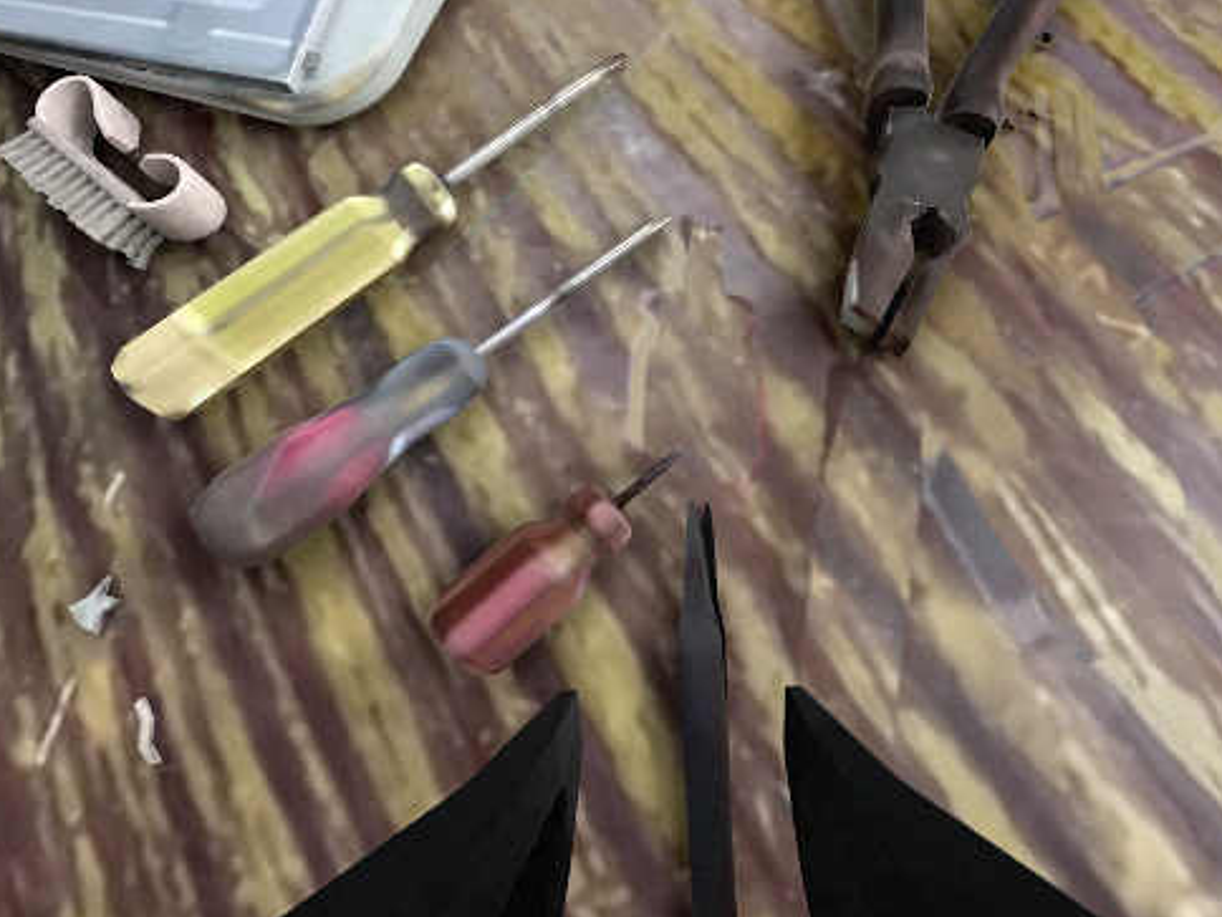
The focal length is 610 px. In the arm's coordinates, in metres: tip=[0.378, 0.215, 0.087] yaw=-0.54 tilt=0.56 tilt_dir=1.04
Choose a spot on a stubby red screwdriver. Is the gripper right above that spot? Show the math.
Stubby red screwdriver: at (533, 584)
Going straight down, the gripper lands at: (683, 688)
Gap right in the picture ~ -0.032 m
Gap up in the picture ~ 0.023 m
Picture right, in the arm's axes = (cos(yaw), sin(yaw)) = (cos(-0.54), sin(-0.54)) = (0.858, -0.514)
Picture up, in the arm's axes = (-sin(yaw), cos(yaw)) = (0.514, 0.858)
Move = gap right * picture right + gap up * picture up = -0.032 * (0.858, -0.514) + 0.023 * (0.514, 0.858) = (-0.016, 0.036) m
Target = tip + move = (0.378, 0.215) + (-0.016, 0.036) = (0.362, 0.251) m
Distance to move = sqrt((-0.016)**2 + 0.036**2) = 0.039 m
Lined up (within 0.02 m)? 0.039 >= 0.02, so no
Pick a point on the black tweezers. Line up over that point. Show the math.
Black tweezers: at (703, 683)
Going straight down, the gripper lands at: (683, 688)
Gap right in the picture ~ 0.004 m
Gap up in the picture ~ 0.000 m
Picture right, in the arm's axes = (cos(yaw), sin(yaw)) = (cos(-0.54), sin(-0.54)) = (0.858, -0.514)
Picture up, in the arm's axes = (-sin(yaw), cos(yaw)) = (0.514, 0.858)
Move = gap right * picture right + gap up * picture up = 0.004 * (0.858, -0.514) + 0.000 * (0.514, 0.858) = (0.003, -0.002) m
Target = tip + move = (0.378, 0.215) + (0.003, -0.002) = (0.381, 0.213) m
Distance to move = sqrt(0.003**2 + (-0.002)**2) = 0.004 m
Already lined up (within 0.02 m)? 0.004 < 0.02, so yes
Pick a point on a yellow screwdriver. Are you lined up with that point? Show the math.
Yellow screwdriver: at (170, 382)
Going straight down, the gripper lands at: (683, 688)
Gap right in the picture ~ -0.127 m
Gap up in the picture ~ 0.074 m
Picture right, in the arm's axes = (cos(yaw), sin(yaw)) = (cos(-0.54), sin(-0.54)) = (0.858, -0.514)
Picture up, in the arm's axes = (-sin(yaw), cos(yaw)) = (0.514, 0.858)
Move = gap right * picture right + gap up * picture up = -0.127 * (0.858, -0.514) + 0.074 * (0.514, 0.858) = (-0.071, 0.129) m
Target = tip + move = (0.378, 0.215) + (-0.071, 0.129) = (0.307, 0.344) m
Distance to move = sqrt((-0.071)**2 + 0.129**2) = 0.147 m
Lined up (within 0.02 m)? 0.147 >= 0.02, so no
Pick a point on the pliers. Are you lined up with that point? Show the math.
Pliers: at (927, 173)
Going straight down, the gripper lands at: (683, 688)
Gap right in the picture ~ 0.071 m
Gap up in the picture ~ 0.132 m
Picture right, in the arm's axes = (cos(yaw), sin(yaw)) = (cos(-0.54), sin(-0.54)) = (0.858, -0.514)
Picture up, in the arm's axes = (-sin(yaw), cos(yaw)) = (0.514, 0.858)
Move = gap right * picture right + gap up * picture up = 0.071 * (0.858, -0.514) + 0.132 * (0.514, 0.858) = (0.129, 0.077) m
Target = tip + move = (0.378, 0.215) + (0.129, 0.077) = (0.507, 0.292) m
Distance to move = sqrt(0.129**2 + 0.077**2) = 0.150 m
Lined up (within 0.02 m)? 0.150 >= 0.02, so no
